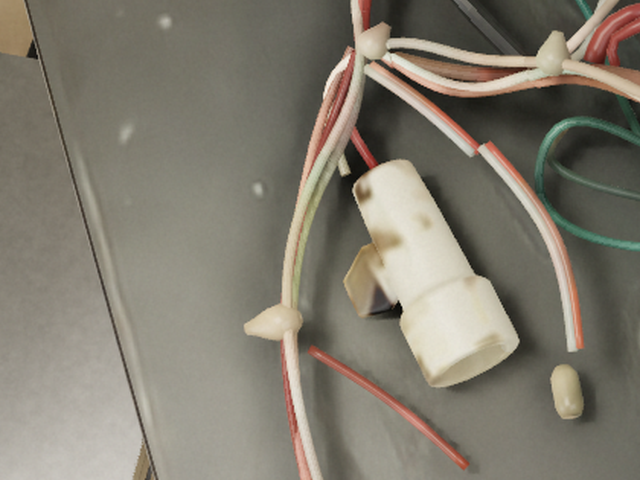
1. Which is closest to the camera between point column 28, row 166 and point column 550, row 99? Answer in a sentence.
Checking point column 28, row 166 against point column 550, row 99, the one with less depth is point column 550, row 99.
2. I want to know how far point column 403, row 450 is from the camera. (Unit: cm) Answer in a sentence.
Point column 403, row 450 sits 40.1 centimeters from the camera.
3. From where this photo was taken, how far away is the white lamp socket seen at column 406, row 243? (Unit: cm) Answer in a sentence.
The white lamp socket seen at column 406, row 243 sits 39.4 centimeters from the camera.
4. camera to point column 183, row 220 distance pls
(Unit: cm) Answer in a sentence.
Point column 183, row 220 is at a depth of 42.5 centimeters.
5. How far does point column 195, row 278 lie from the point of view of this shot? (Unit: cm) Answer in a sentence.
The range from the camera to point column 195, row 278 is 42.0 centimeters.
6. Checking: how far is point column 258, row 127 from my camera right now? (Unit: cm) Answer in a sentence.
From where the picture was taken, point column 258, row 127 is about 42.8 centimeters away.
